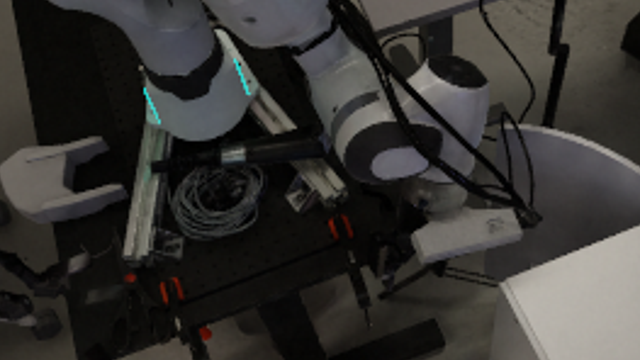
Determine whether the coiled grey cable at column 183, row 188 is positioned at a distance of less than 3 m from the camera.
yes
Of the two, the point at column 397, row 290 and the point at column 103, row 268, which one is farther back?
That would be the point at column 397, row 290.
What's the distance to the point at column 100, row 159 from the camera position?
It's 1.32 m away.
